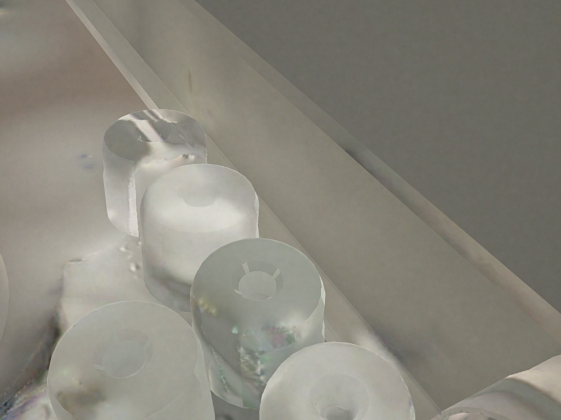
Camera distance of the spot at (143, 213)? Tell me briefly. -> Maybe 28.3 cm.
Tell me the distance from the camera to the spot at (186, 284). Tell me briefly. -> Approximately 28.8 cm.
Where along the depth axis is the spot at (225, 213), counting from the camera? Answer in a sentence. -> It's about 27.9 cm away.
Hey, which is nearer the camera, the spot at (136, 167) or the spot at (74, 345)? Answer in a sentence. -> The spot at (74, 345) is closer.
